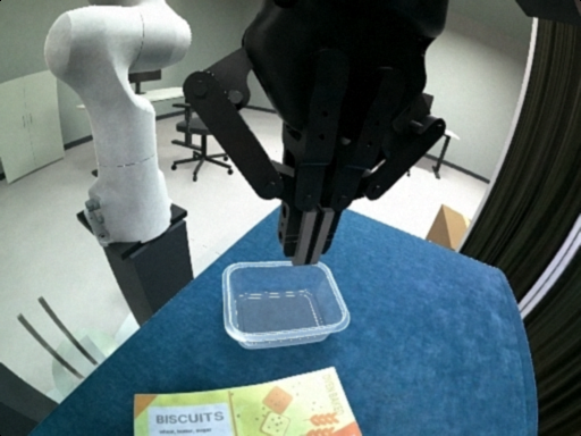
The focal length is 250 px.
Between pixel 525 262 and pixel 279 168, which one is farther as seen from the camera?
pixel 525 262

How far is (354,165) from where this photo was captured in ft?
0.33

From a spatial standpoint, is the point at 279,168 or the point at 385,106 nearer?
the point at 385,106

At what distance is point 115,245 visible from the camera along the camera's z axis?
357 mm

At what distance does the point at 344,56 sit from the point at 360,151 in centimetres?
3.9

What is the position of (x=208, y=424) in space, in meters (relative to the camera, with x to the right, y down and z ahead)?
(-0.072, 0.180, 0.158)

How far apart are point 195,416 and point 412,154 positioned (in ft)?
0.84

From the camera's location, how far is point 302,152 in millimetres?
93

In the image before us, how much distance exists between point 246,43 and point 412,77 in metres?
0.07

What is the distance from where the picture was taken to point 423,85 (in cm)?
9.2

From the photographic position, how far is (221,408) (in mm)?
174

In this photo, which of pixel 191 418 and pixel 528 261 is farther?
pixel 528 261

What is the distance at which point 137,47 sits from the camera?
0.791 feet

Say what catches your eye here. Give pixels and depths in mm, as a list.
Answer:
- clear plastic container (254, 298): 342 mm

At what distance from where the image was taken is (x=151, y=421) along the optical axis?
5.66 inches

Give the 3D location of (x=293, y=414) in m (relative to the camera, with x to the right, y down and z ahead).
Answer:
(0.003, 0.179, 0.178)

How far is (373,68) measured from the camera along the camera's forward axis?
82 millimetres

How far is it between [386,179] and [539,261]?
2.097 feet
